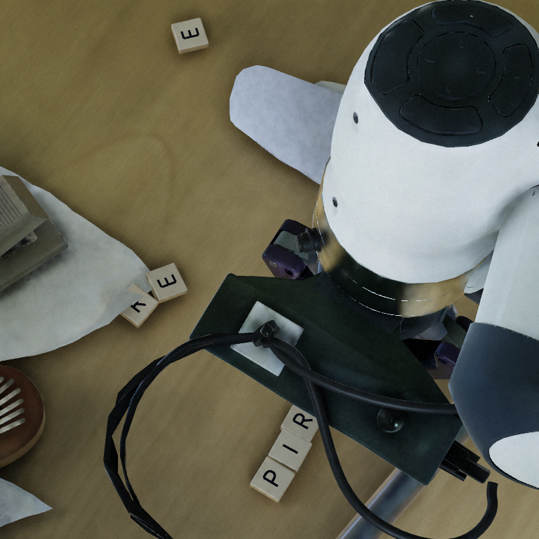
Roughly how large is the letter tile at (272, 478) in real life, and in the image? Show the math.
Real size ~ 1.9 cm
Edge pixels: (263, 494), (281, 464)
Size in the image = sqrt((281 - 263)**2 + (494 - 464)**2) = 35 px
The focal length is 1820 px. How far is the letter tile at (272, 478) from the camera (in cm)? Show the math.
Depth = focal length * real size / size in the image = 1820 * 1.9 / 35 = 98.8 cm
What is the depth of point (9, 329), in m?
1.048
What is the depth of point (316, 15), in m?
1.148
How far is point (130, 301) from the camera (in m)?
1.059
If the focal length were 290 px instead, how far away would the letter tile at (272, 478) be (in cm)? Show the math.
Depth = focal length * real size / size in the image = 290 * 1.9 / 35 = 15.7 cm
